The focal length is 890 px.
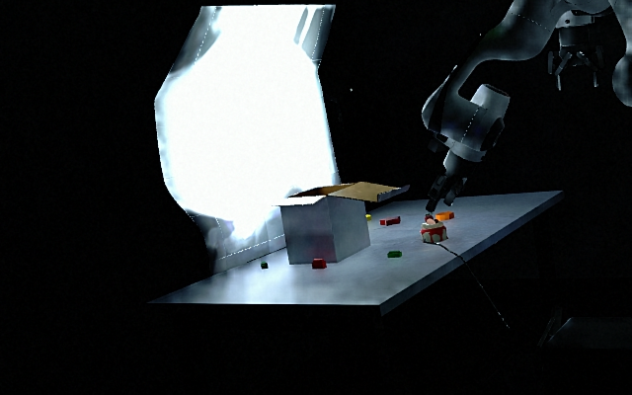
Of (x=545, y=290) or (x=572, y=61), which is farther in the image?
(x=545, y=290)

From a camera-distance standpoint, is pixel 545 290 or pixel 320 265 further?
pixel 545 290

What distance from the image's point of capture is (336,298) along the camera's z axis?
5.927ft

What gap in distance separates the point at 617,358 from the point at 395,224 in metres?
1.191

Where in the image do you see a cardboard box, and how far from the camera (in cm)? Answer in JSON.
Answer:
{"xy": [329, 229], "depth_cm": 214.5}

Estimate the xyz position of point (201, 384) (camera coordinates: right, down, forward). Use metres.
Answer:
(-0.267, 0.438, 2.080)

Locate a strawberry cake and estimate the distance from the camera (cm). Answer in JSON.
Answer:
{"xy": [433, 233], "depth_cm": 221.1}

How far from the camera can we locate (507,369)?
187.4 cm

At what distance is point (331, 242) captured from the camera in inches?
84.61

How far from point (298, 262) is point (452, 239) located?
0.389m

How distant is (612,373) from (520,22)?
0.851 metres

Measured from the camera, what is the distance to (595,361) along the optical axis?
4.699 feet

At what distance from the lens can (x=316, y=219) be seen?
84.95 inches

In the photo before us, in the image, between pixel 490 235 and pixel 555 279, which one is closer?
pixel 490 235

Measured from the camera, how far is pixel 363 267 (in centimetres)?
206.3

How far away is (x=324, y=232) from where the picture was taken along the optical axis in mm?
2153

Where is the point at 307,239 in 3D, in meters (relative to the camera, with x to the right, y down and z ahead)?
(-0.021, 0.103, 2.182)

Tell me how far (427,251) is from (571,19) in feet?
2.340

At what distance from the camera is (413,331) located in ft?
9.805
